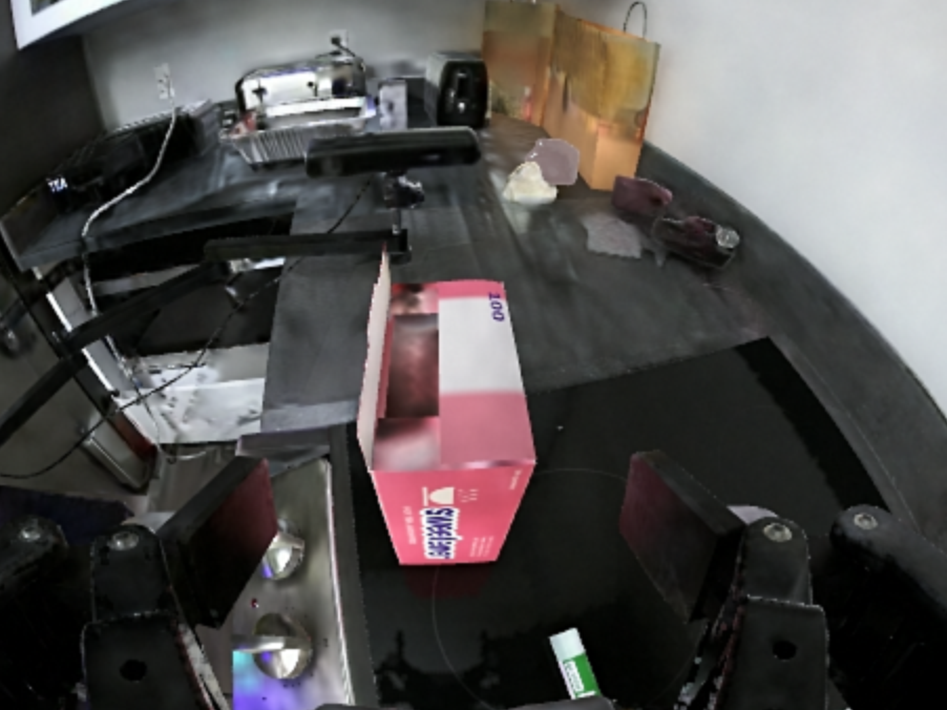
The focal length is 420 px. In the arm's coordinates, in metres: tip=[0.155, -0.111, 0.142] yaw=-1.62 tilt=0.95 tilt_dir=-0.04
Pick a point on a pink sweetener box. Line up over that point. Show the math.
Pink sweetener box: pixel (439, 500)
Spot straight below the gripper: (443, 601)
Error right in the image ≈ -0.002 m
Error up in the image ≈ 0.028 m
Image right, in the arm's axes = (cos(yaw), sin(yaw)) = (cos(-1.62), sin(-1.62)) = (-0.049, -0.999)
Image up, in the arm's axes = (-sin(yaw), cos(yaw)) = (0.999, -0.049)
Move = error right × image right + error up × image up = -0.002 × (-0.049, -0.999) + 0.028 × (0.999, -0.049) = (0.028, 0.001) m
New position = tip + move = (0.155, -0.111) + (0.028, 0.001) = (0.183, -0.110) m
Distance to move = √(0.028² + 0.001²) = 0.028 m
Lined up before moving (within 0.02 m)? 0.028 ≥ 0.02, so no
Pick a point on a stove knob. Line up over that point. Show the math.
Stove knob: pixel (278, 660)
Spot straight below the gripper: (443, 601)
Error right in the image ≈ -0.108 m
Error up in the image ≈ -0.055 m
Image right, in the arm's axes = (cos(yaw), sin(yaw)) = (cos(-1.62), sin(-1.62)) = (-0.049, -0.999)
Image up, in the arm's axes = (-sin(yaw), cos(yaw)) = (0.999, -0.049)
Move = error right × image right + error up × image up = -0.108 × (-0.049, -0.999) + (-0.055) × (0.999, -0.049) = (-0.050, 0.111) m
New position = tip + move = (0.155, -0.111) + (-0.050, 0.111) = (0.105, 0.000) m
Distance to move = √((-0.050)² + 0.111²) = 0.122 m
Lined up before moving (within 0.02 m)? 0.122 ≥ 0.02, so no
